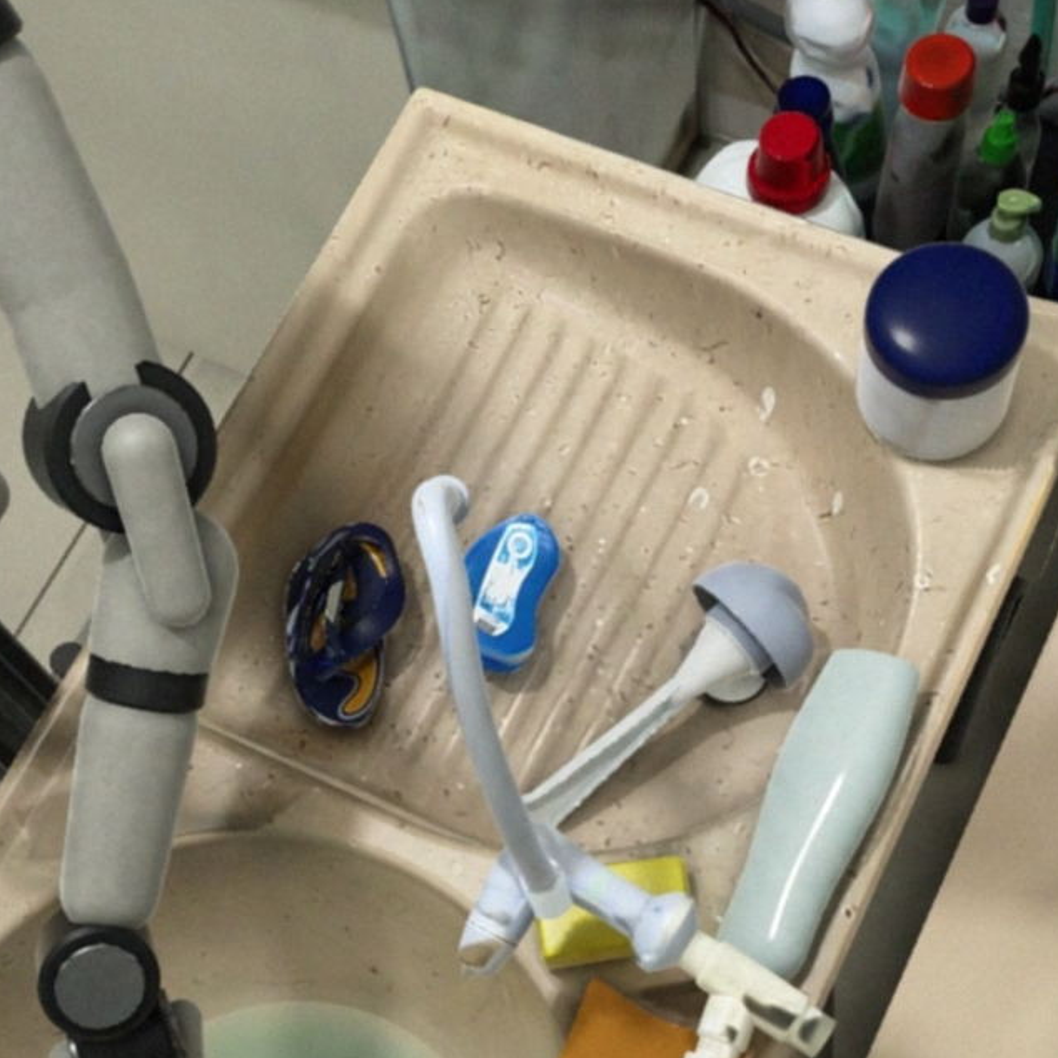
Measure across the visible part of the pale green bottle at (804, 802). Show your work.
Real size ≈ 6.5 cm
Edge pixels: (767, 786), (865, 830)
Size in the image = √((865 − 767)² + (830 − 786)²) = 107 px
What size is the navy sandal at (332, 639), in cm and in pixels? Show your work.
Real size ≈ 13.4 cm
Edge pixels: (310, 715), (367, 522)
Size in the image = √((367 − 310)² + (715 − 522)²) = 201 px
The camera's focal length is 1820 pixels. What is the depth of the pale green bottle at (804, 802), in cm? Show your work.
Distance = focal length × real size ÷ size in the image = 1820 × 6.5 ÷ 107 = 110.6 cm
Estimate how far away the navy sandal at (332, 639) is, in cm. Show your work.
Distance = focal length × real size ÷ size in the image = 1820 × 13.4 ÷ 201 = 121.3 cm
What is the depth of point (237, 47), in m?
1.630
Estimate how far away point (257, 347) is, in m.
2.224
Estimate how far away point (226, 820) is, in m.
1.128
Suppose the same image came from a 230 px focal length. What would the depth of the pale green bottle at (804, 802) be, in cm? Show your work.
Distance = focal length × real size ÷ size in the image = 230 × 6.5 ÷ 107 = 14.0 cm
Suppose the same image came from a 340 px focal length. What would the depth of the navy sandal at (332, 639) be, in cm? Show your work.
Distance = focal length × real size ÷ size in the image = 340 × 13.4 ÷ 201 = 22.7 cm
